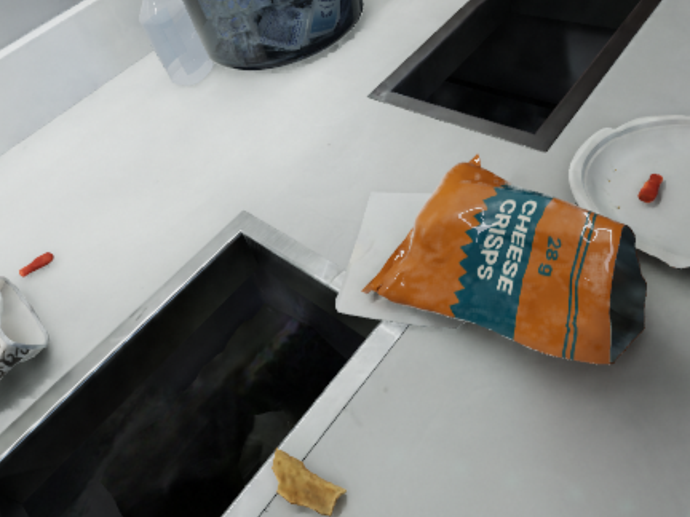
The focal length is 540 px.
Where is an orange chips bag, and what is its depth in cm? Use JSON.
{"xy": [542, 267], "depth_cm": 29.6}
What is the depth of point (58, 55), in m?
0.668
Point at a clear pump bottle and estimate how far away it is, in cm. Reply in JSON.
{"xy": [190, 67], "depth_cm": 65.1}
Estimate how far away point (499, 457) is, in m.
0.300
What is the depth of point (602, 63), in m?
0.508
